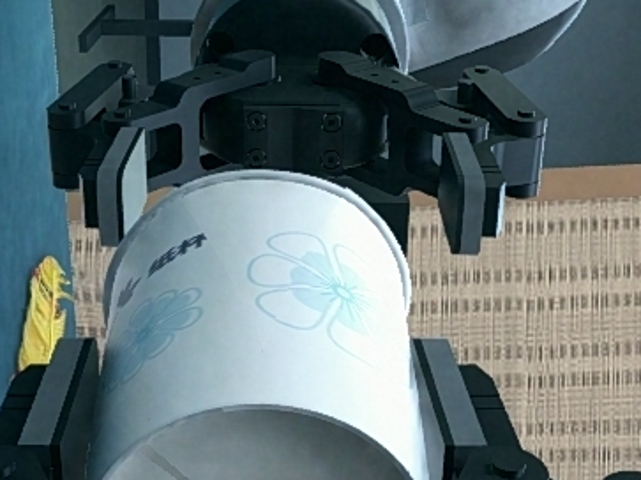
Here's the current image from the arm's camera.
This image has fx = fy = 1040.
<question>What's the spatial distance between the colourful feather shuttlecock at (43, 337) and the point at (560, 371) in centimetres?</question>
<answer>about 56.6 cm</answer>
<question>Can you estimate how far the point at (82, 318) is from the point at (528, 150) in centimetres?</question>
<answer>about 84.8 cm</answer>
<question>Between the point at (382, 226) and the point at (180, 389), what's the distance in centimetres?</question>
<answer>about 8.3 cm</answer>
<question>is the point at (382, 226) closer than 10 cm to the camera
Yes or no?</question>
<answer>no</answer>
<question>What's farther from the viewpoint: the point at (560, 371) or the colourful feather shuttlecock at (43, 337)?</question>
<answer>the point at (560, 371)</answer>
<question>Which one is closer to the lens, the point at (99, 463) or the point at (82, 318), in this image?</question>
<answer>the point at (99, 463)</answer>
